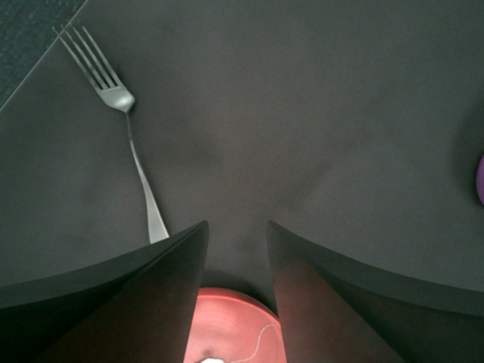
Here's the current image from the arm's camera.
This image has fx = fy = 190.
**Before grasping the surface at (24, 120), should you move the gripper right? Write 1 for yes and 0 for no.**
0

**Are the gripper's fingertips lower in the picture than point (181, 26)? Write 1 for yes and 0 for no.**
1

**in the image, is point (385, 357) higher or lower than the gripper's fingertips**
lower

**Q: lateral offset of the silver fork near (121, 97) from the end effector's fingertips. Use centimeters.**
left 9.5

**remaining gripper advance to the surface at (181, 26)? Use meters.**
0.127

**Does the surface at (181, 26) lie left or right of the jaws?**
left

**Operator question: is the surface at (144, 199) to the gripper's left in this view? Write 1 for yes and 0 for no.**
1

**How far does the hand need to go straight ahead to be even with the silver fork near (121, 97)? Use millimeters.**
96

